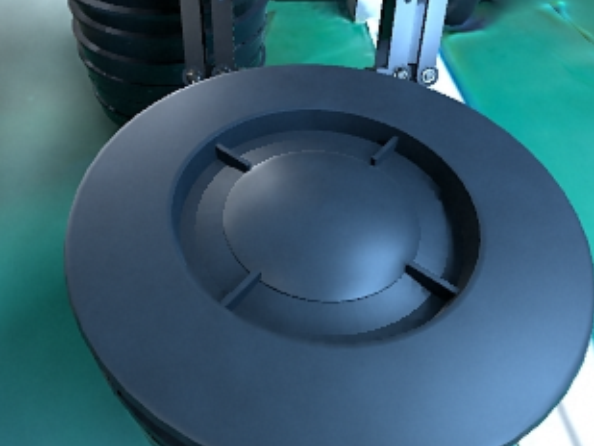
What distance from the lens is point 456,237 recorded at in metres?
0.10

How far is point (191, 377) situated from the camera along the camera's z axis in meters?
0.07

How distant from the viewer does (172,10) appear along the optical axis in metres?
0.21

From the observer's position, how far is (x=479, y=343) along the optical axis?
0.08 metres

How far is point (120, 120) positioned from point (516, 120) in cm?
25.0

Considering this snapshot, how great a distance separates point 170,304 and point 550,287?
73 millimetres

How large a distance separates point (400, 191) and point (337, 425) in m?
0.06

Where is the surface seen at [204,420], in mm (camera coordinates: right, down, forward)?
(-15, 32, 68)

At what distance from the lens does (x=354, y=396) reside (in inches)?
2.86

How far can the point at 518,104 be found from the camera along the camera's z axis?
1.034 feet

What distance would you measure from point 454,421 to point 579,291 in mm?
39

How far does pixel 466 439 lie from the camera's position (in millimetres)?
70

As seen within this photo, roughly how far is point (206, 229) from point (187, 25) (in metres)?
0.08

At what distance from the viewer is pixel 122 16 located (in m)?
0.21

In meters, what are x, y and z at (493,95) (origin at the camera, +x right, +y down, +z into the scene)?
(0.128, -0.083, 0.320)

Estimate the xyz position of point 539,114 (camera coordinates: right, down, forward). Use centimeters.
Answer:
(15.2, -6.8, 31.0)

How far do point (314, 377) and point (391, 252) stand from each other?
0.03 metres

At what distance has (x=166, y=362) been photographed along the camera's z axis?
73mm
